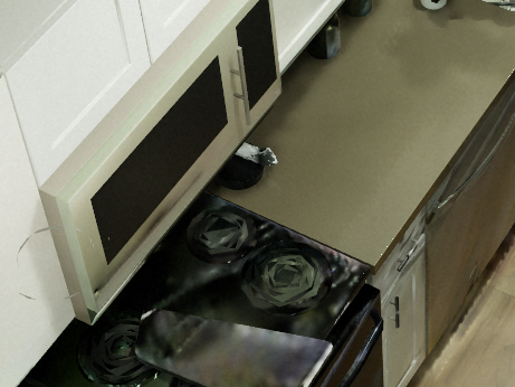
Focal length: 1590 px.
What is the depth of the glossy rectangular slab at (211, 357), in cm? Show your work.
Actual size ≈ 45.2 cm
Endpoints: (135, 343), (316, 378)
Size in the image = √((316 − 135)² + (378 − 343)²) = 184 px
Depth = focal length × actual size / size in the image = 1590 × 45.2 / 184 = 390.6 cm
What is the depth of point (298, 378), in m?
3.792
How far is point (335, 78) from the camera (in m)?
4.461
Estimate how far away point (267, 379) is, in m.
3.791
